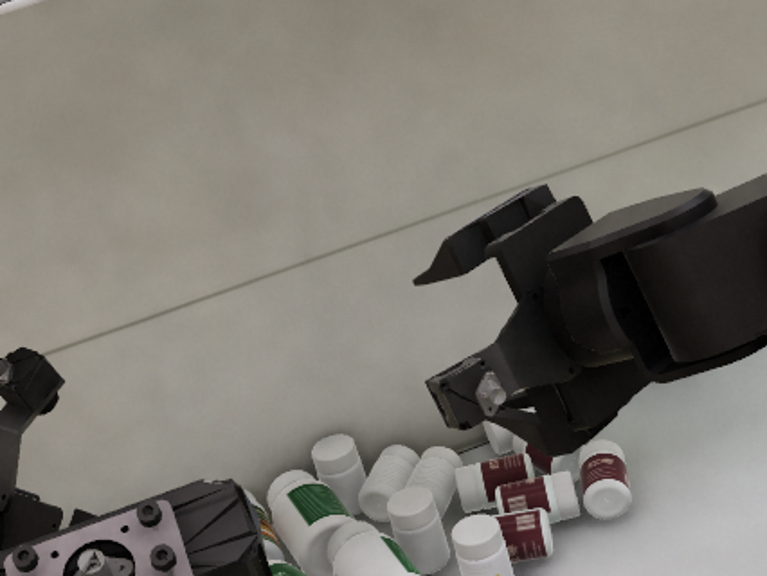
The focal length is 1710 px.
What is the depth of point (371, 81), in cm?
115.0
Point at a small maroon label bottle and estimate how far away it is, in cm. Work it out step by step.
Position in the image: (604, 485)
Endpoints: (599, 450), (610, 518)
Apparent span = sqrt((610 - 599)**2 + (518 - 450)**2) = 69 px
Actual span ~ 4.8 cm
Distance from the camera = focal length * actual span / apparent span = 1710 * 4.8 / 69 = 119.0 cm
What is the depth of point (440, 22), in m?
1.148
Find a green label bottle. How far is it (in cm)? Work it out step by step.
Position in the image: (305, 506)
Endpoints: (288, 547), (343, 505)
Apparent span = sqrt((343 - 288)**2 + (547 - 505)**2) = 69 px
Actual span ~ 4.7 cm
Distance from the camera = focal length * actual span / apparent span = 1710 * 4.7 / 69 = 116.5 cm
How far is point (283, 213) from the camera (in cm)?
117.0
